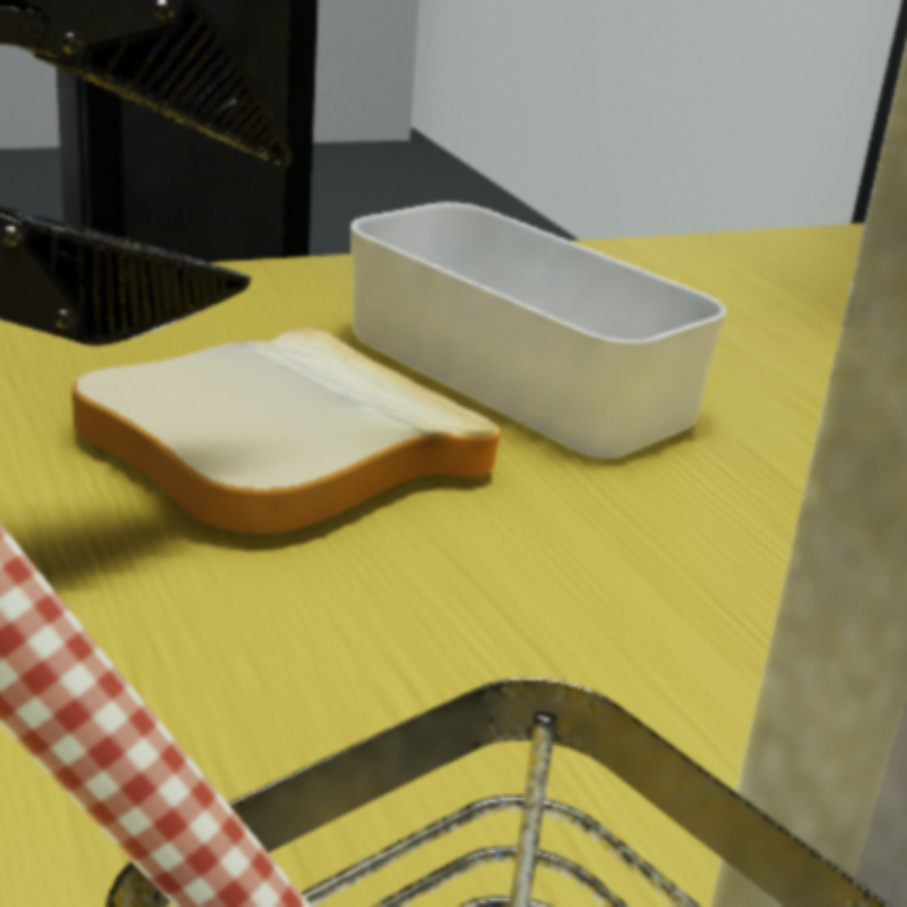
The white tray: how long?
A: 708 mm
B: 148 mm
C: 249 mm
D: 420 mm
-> B: 148 mm
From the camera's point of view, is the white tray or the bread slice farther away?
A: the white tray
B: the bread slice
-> A: the white tray
